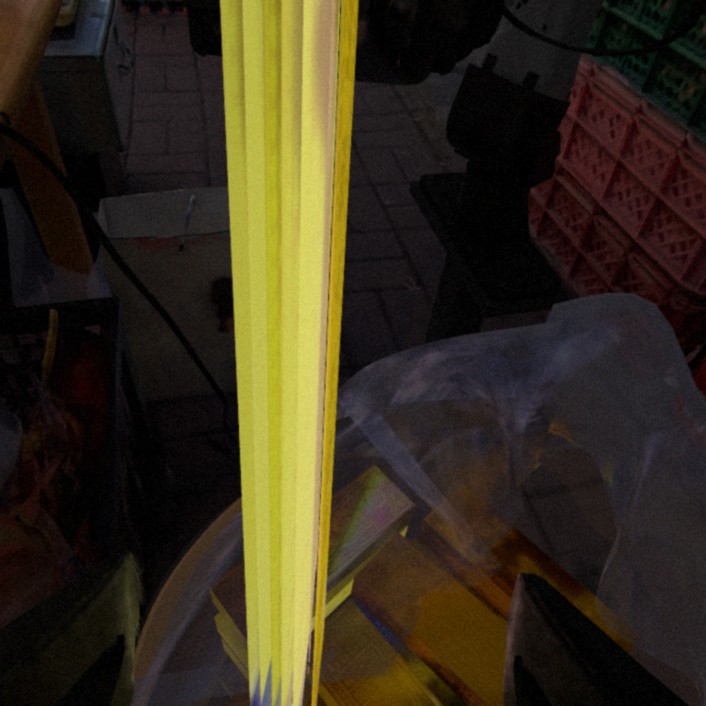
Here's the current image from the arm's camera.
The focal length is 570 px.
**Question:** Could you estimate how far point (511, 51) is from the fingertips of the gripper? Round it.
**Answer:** 45 cm.

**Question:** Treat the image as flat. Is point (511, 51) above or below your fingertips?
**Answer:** Above.

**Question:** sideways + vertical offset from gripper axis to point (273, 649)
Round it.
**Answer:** Left by 1 cm and down by 5 cm.

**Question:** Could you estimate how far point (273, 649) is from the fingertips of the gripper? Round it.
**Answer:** 6 cm.

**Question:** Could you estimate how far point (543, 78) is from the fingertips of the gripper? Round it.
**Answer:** 43 cm.

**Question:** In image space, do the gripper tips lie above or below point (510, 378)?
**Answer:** Below.

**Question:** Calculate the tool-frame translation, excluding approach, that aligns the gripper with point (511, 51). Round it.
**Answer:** Right by 12 cm and up by 12 cm.

